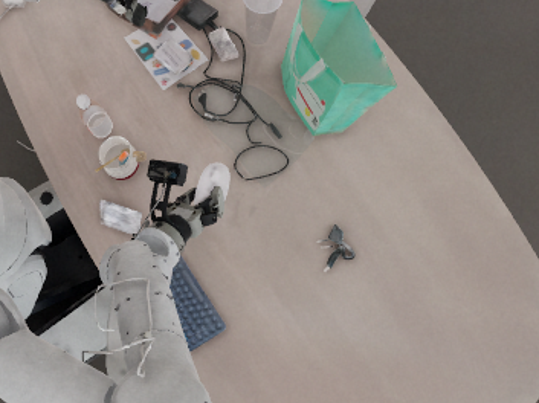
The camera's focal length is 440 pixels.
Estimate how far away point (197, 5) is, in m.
1.102
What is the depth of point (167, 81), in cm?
107.1
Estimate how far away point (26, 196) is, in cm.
84.6
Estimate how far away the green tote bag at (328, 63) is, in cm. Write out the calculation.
Real size ≈ 27.5 cm
Opposite edges: (296, 14), (363, 114)
Size in pixels = √((363 − 296)² + (114 − 14)²) = 120 px
Distance = focal length × real size / size in pixels = 440 × 27.5 / 120 = 100.8 cm
